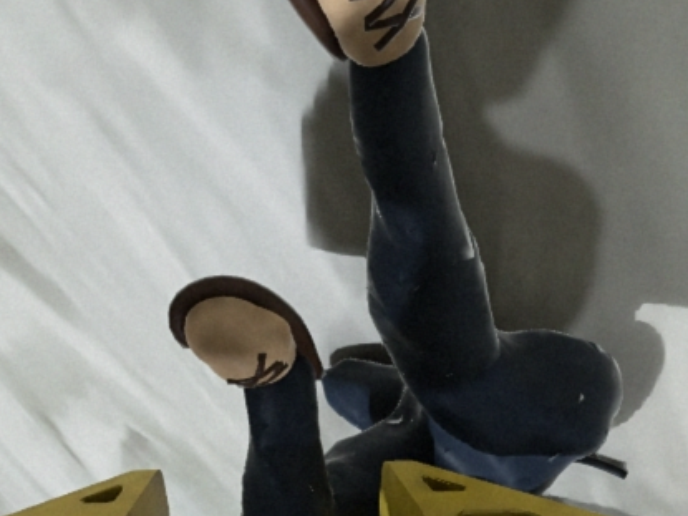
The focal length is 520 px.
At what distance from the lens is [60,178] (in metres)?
0.150

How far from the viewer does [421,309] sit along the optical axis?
9.0 cm

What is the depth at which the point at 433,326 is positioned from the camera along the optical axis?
0.300ft

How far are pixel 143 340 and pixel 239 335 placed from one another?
0.122 metres

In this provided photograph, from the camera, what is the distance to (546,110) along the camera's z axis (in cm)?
12.6

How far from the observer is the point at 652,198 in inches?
5.14

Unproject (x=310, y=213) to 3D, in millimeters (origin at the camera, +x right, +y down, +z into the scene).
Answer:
(-10, -11, 143)

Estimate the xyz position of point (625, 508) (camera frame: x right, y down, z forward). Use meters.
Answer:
(0.087, 0.080, 0.171)

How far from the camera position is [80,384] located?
18.9cm

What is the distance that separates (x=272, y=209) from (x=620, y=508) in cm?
14.4

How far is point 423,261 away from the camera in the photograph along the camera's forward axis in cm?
8.5

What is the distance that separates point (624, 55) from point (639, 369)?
78 millimetres

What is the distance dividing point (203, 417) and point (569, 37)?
156 mm

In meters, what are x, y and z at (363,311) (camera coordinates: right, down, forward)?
(0.004, 0.017, 0.154)

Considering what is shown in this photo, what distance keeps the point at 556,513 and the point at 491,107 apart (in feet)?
0.284

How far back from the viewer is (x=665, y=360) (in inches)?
5.78

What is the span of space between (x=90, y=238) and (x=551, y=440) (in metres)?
0.139

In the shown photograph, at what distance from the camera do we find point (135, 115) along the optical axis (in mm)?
139
